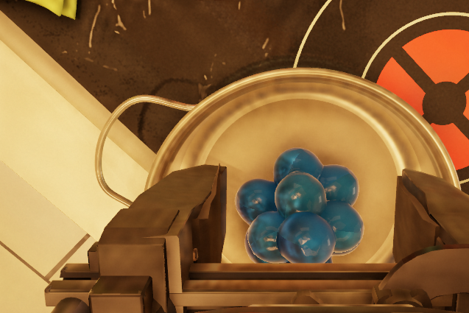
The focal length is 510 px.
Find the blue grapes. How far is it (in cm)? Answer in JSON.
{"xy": [314, 230], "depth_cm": 15.0}
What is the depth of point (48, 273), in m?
0.162
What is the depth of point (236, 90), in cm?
14.8
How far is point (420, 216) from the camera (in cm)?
10.6
